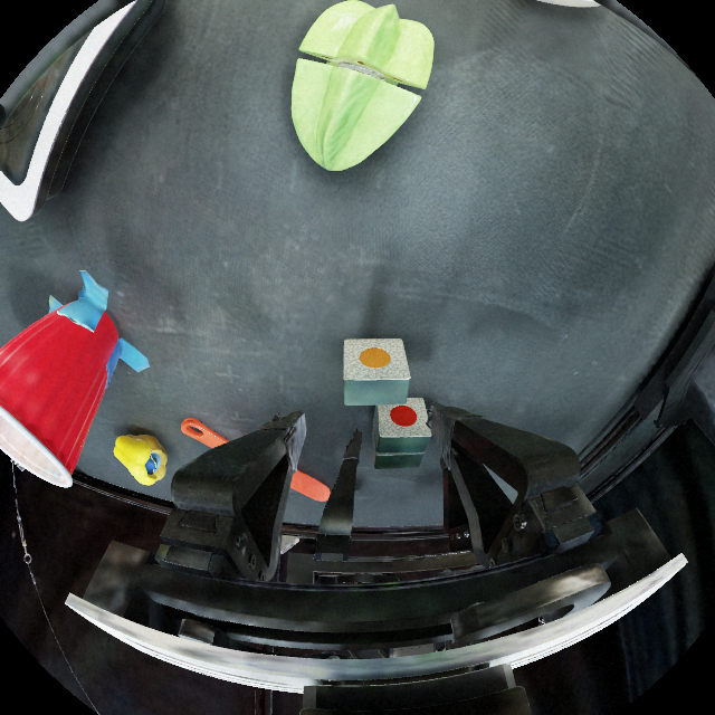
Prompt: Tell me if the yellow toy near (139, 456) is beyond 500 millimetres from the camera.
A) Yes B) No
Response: B

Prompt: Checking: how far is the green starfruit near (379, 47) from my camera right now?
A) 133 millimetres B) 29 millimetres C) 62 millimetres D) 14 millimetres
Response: C

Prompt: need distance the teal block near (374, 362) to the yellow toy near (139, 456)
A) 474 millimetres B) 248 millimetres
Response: B

